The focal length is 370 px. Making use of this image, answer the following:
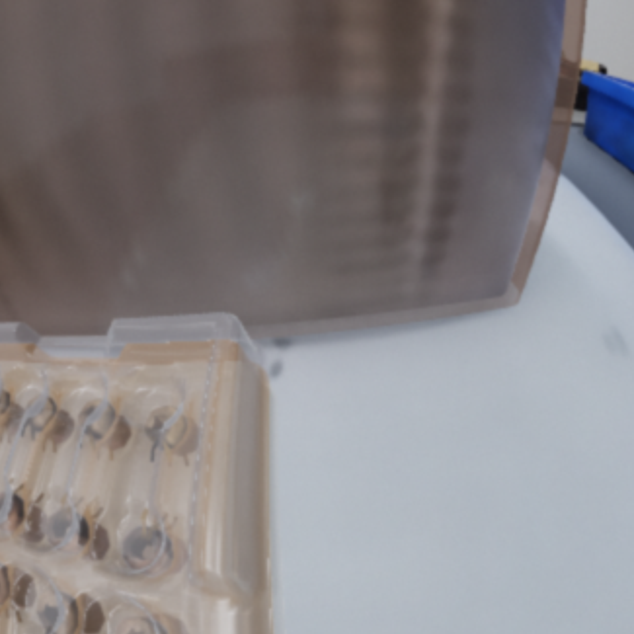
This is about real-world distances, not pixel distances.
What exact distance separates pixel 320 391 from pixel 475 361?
41 millimetres

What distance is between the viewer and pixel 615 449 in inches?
2.58

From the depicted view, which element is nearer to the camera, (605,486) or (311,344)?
(605,486)

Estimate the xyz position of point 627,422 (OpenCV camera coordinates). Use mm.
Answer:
(79, 31, 69)

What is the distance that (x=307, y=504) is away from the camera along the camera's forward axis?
0.07m

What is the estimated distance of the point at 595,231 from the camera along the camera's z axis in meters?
0.13

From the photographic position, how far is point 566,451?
69 mm

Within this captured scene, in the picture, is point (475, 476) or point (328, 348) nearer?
point (475, 476)

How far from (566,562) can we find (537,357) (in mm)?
55

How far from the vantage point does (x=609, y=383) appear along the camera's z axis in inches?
3.09

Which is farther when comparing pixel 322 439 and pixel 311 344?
pixel 311 344

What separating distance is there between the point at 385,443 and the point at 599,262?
11.2 centimetres

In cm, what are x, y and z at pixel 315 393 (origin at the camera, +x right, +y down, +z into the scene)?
(-0.1, 1.9, 8.9)

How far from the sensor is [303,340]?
10.1cm

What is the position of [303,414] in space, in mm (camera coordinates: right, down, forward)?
(-3, 23, 85)

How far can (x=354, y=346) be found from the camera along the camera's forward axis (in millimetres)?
99

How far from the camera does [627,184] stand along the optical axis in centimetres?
16.1

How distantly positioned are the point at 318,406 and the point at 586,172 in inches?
8.48

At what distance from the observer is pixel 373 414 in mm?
84

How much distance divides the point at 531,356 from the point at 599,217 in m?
0.11
